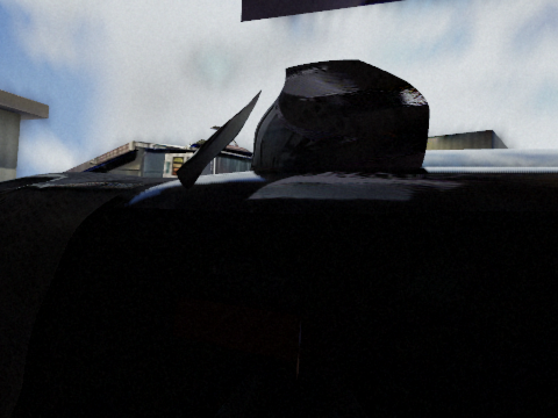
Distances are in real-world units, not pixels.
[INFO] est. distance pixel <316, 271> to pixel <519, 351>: 6.6 centimeters
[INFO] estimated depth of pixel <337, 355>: 12.2 centimeters
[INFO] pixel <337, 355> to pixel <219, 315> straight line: 4.9 centimeters
